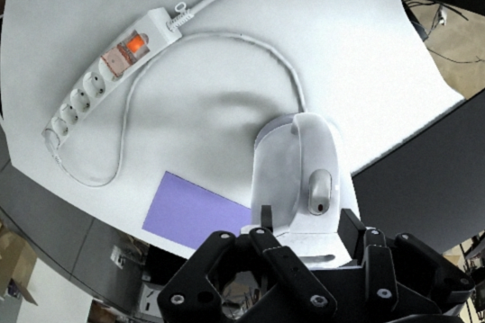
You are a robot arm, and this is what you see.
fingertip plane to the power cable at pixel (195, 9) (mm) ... 83
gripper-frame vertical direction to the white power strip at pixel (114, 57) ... up
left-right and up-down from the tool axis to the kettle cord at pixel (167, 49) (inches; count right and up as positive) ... [-6, 6]
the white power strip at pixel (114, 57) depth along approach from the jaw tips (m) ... 0.07
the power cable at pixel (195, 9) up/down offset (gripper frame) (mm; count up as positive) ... 194
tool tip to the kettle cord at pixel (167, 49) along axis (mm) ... 119
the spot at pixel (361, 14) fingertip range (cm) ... 24
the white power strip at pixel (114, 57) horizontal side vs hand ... left
